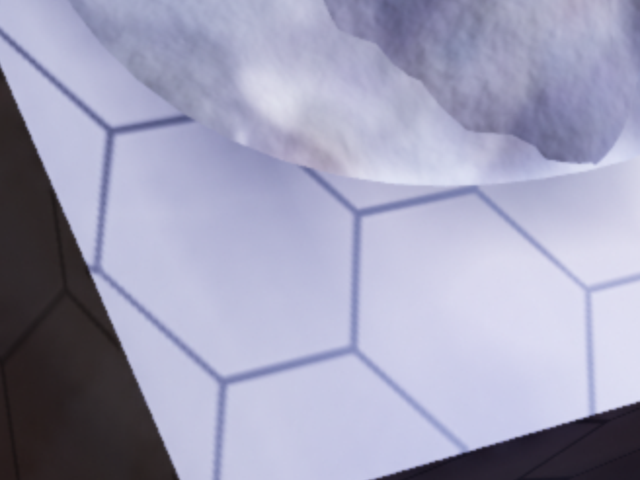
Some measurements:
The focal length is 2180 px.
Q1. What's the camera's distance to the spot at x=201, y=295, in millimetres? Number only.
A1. 189

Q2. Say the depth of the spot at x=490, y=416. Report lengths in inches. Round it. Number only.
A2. 8

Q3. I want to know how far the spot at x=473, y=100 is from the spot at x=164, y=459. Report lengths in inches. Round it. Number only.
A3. 2

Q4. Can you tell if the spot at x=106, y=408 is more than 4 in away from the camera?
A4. Yes

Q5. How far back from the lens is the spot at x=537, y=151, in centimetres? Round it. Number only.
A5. 22

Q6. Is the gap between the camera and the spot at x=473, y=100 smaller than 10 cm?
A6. No

